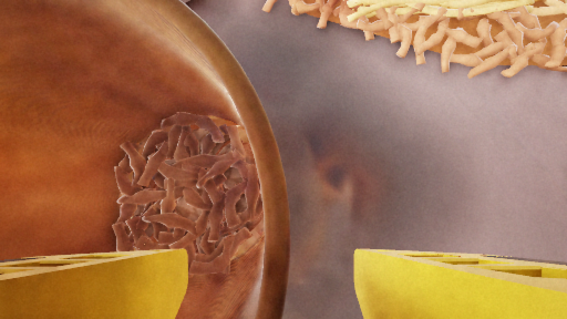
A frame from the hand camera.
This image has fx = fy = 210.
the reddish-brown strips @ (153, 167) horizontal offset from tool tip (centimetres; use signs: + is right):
-14
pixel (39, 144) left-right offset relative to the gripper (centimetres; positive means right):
-21
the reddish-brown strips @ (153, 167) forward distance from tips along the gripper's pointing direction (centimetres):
17
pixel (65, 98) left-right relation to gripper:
left
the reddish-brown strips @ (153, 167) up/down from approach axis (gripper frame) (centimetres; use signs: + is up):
2
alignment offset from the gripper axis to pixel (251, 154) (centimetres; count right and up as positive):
-4, 3
